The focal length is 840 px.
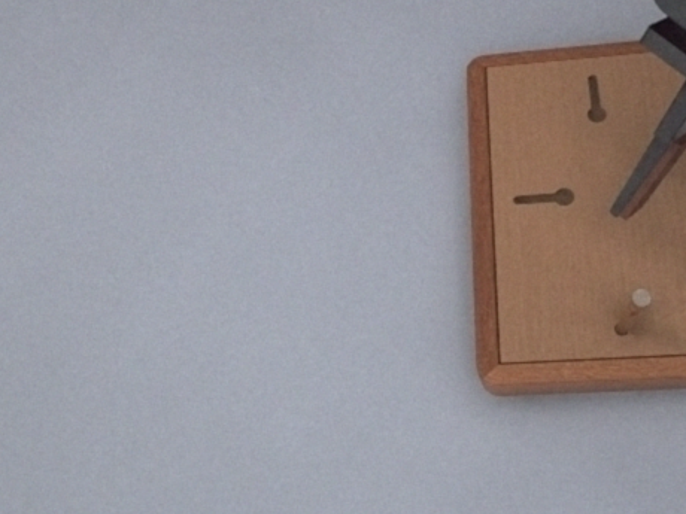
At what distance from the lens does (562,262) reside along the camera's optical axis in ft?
1.199

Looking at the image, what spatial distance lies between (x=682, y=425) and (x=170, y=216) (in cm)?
26.9

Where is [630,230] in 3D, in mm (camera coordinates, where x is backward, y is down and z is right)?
(-364, -12, 128)

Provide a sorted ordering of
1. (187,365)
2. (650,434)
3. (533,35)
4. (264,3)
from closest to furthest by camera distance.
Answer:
(650,434) < (187,365) < (533,35) < (264,3)

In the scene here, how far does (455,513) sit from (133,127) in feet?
0.897

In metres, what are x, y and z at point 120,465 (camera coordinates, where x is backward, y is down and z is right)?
(-0.397, 0.094, -0.100)

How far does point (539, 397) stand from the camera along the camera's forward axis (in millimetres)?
365

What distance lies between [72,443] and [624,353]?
0.254 m

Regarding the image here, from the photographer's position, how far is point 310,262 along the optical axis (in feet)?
1.372

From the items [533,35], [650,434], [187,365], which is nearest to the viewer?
[650,434]

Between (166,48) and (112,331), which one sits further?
(166,48)

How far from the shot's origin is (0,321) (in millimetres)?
445

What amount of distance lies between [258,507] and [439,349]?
0.104 m

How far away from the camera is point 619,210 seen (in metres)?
0.305

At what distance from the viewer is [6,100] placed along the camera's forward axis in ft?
1.669

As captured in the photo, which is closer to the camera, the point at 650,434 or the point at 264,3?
the point at 650,434

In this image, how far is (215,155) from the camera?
45.9 cm

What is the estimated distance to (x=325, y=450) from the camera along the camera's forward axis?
377 millimetres

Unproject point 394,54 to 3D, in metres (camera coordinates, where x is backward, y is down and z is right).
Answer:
(-0.461, -0.112, 0.028)

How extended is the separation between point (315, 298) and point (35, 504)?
0.508 feet

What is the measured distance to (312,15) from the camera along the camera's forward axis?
0.485m

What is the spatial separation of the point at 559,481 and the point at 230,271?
0.613 ft

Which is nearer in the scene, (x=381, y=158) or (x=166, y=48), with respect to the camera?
(x=381, y=158)
